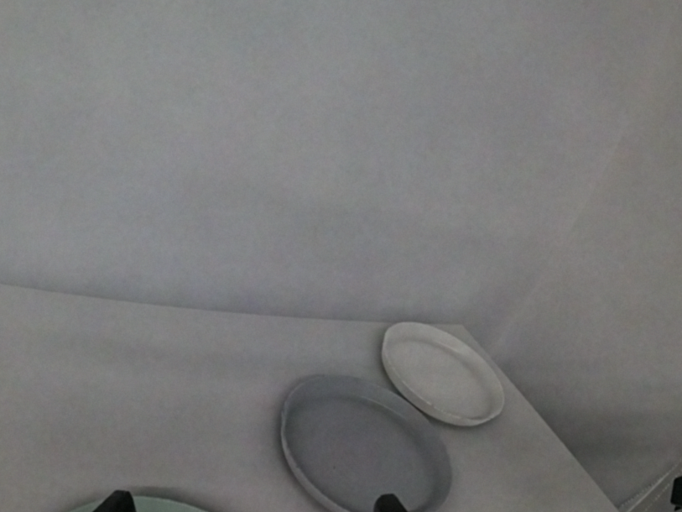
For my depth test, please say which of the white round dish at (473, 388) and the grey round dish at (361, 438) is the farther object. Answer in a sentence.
Measured from the camera, the farther of the white round dish at (473, 388) and the grey round dish at (361, 438) is the white round dish.
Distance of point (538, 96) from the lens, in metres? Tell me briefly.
Along the camera's viewing axis, point (538, 96) is 0.60m out.
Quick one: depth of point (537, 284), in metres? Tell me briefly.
The camera is separated from point (537, 284) by 0.87m.
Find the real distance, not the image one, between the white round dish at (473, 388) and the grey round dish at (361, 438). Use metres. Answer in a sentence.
The straight-line distance between the white round dish at (473, 388) and the grey round dish at (361, 438) is 0.23m.
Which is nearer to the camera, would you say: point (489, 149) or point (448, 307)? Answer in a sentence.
Looking at point (489, 149) and point (448, 307), the camera sits closer to point (489, 149).
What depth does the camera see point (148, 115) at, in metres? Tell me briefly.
Looking through the camera, point (148, 115) is about 0.40m away.
